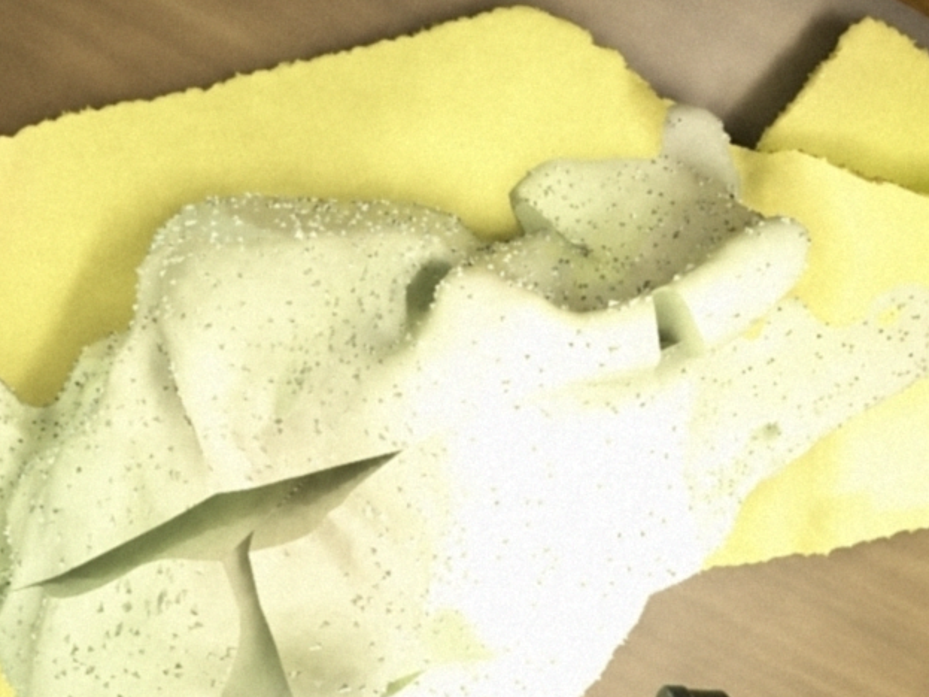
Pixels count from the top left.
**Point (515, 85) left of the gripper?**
No.

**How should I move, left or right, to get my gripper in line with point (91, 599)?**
Left.

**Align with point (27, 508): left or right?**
Left.

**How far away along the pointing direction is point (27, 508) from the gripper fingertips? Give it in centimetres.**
7.4 centimetres.

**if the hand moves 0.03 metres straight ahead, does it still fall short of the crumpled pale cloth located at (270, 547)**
Yes.

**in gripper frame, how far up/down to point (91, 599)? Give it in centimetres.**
Down: 1.7 centimetres.

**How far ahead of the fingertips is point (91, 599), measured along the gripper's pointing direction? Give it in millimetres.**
56 millimetres.

